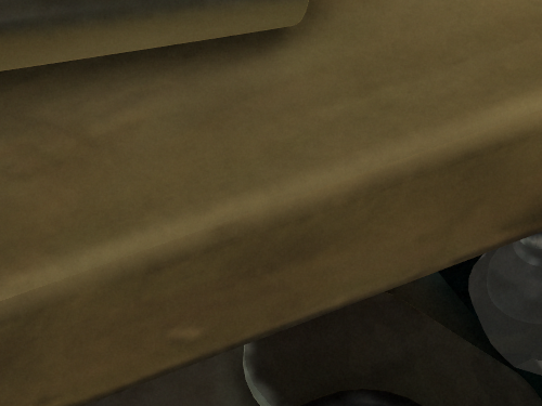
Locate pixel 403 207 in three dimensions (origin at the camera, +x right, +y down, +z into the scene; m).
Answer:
(0.019, 0.001, 0.280)

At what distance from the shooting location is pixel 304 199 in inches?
10.60

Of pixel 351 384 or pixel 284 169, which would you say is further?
pixel 351 384

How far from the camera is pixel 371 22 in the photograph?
296mm

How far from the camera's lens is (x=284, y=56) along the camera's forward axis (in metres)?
0.289

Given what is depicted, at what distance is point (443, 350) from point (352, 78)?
0.219 metres

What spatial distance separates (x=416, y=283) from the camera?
0.524 metres

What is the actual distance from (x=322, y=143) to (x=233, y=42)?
2.6 cm

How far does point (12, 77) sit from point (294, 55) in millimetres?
41

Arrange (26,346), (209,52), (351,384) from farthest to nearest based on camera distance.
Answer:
(351,384)
(209,52)
(26,346)

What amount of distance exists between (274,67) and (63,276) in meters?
0.051

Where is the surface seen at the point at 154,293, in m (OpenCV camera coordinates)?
(-0.016, 0.012, 0.265)

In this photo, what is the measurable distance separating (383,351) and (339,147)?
0.738 feet

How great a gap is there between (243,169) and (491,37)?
1.88 inches

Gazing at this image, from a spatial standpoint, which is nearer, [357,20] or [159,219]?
[159,219]

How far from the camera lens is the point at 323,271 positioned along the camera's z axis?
0.280 metres

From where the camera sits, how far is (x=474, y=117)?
0.280 m

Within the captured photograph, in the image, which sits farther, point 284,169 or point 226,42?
point 226,42

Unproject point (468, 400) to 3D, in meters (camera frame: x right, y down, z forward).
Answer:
(0.048, 0.048, 0.484)

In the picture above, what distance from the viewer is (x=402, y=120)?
0.279 m

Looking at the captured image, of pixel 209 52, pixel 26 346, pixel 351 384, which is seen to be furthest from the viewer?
pixel 351 384

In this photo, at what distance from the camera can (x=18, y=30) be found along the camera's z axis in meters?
0.268

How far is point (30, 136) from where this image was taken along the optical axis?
27.4cm
